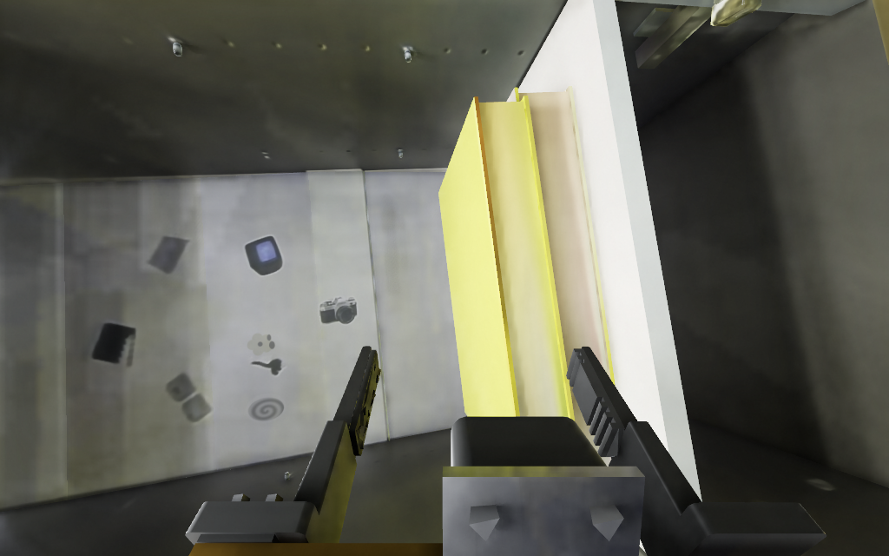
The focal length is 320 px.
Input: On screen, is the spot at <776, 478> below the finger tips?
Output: yes
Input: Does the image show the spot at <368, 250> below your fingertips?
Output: no
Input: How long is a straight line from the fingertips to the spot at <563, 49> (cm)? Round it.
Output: 24
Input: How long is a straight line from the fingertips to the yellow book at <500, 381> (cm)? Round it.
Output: 8
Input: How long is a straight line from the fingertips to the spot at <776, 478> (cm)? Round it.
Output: 31
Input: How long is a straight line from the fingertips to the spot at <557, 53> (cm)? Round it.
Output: 24
